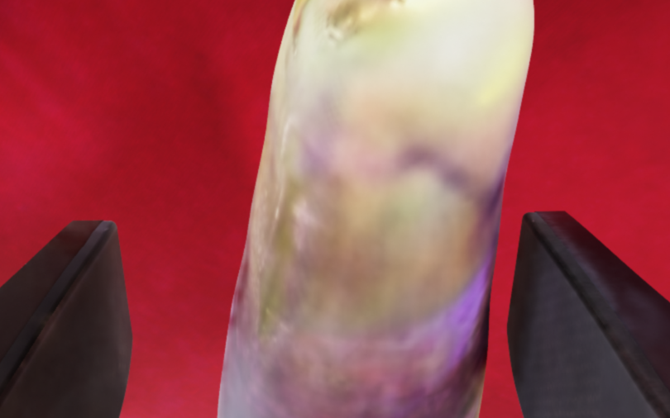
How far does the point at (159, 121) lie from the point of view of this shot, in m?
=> Around 0.271 m.
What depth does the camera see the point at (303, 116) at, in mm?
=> Around 91 mm.
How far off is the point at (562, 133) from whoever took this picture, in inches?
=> Around 9.6 in.
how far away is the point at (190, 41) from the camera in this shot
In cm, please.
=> Around 24.6 cm.
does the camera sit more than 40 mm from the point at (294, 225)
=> Yes.
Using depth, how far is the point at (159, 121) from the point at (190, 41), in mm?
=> Around 35 mm.
